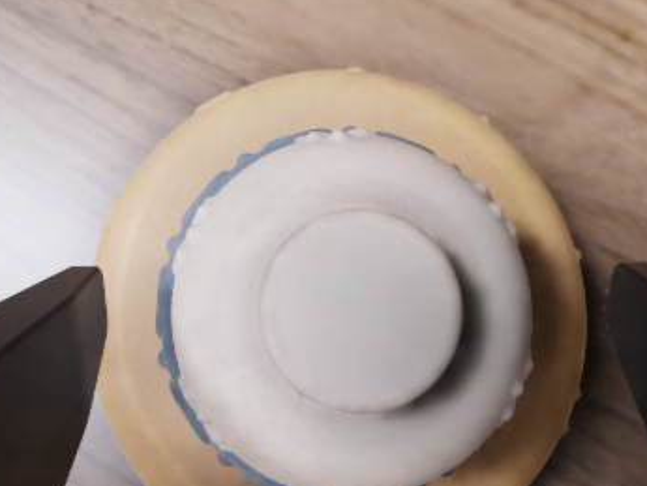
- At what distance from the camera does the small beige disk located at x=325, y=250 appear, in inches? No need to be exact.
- About 4 in.
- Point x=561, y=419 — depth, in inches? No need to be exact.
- About 6 in.
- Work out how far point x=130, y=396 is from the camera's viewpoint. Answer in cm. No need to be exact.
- About 14 cm.
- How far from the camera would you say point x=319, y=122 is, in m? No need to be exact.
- About 0.15 m.
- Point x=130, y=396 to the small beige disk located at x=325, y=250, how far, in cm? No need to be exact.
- About 6 cm.
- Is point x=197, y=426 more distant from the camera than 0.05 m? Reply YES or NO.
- YES.
